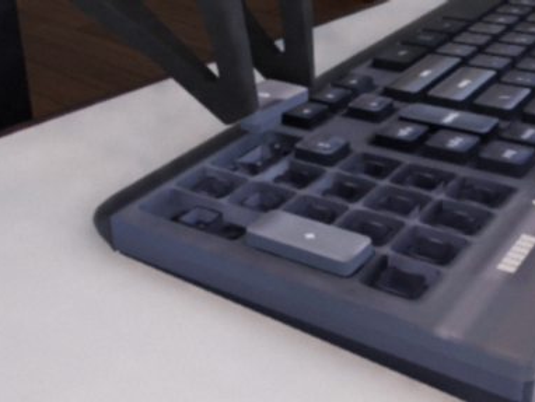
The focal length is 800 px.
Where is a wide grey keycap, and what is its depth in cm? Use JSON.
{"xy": [304, 247], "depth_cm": 22.2}
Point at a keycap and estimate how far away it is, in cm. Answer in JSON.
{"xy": [482, 30], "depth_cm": 39.4}
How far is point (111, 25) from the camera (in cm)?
26.6
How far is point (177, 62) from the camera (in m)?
0.263
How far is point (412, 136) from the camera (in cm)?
28.5
